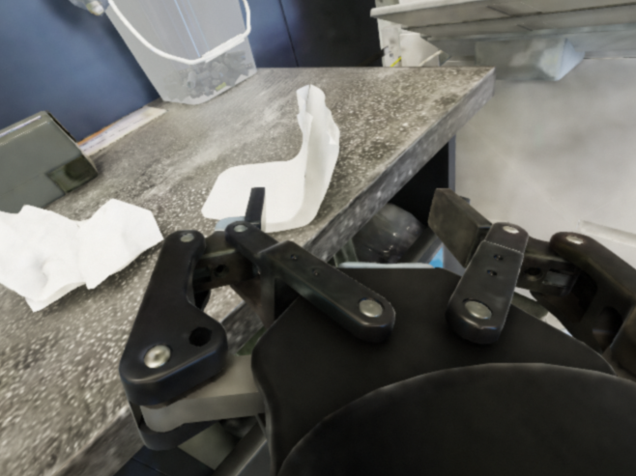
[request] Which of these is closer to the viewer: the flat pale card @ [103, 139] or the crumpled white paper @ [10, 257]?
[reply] The crumpled white paper.
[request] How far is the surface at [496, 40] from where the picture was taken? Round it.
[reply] Estimated at 50 centimeters.
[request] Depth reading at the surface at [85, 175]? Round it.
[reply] Somewhere near 39 centimeters.
